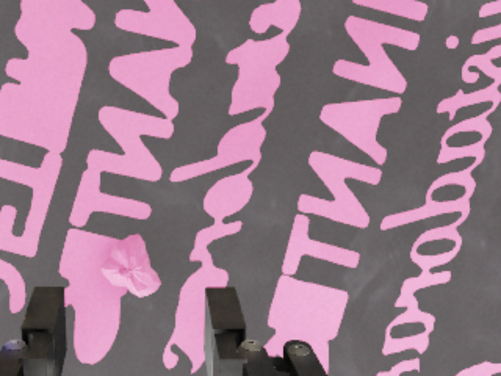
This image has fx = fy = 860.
Input: Width of the crumpled pink scrap at (138, 273) please. Reply in plain English.
Output: Approximately 1.2 cm.
